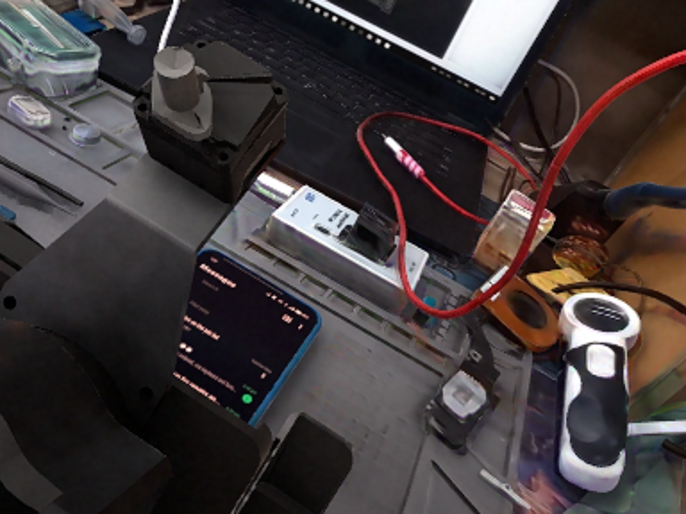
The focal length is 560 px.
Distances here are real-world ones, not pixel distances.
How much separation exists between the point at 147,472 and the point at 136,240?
0.053 metres

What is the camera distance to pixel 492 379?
12.64 inches

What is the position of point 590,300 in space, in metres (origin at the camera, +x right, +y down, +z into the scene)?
(0.167, 0.030, 0.383)

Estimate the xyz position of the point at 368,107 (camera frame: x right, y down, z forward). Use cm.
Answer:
(2.4, -13.9, 52.4)

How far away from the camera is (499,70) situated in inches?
21.67

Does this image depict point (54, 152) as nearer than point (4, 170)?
No

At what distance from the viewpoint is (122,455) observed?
102mm

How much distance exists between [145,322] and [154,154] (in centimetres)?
4.0

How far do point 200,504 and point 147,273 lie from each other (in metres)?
0.055

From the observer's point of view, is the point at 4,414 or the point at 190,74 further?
the point at 190,74

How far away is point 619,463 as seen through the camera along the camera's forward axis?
0.920 feet

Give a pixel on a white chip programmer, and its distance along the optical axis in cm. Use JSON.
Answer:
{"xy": [358, 240], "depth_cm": 33.4}

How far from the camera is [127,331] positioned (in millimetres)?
130

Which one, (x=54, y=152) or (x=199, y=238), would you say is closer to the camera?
(x=199, y=238)

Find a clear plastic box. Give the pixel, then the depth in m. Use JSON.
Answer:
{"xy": [47, 52], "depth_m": 0.352}

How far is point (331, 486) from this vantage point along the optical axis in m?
0.157

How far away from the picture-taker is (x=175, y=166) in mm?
132

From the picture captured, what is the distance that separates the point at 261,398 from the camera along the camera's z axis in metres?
0.250

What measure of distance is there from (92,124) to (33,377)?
0.309 metres
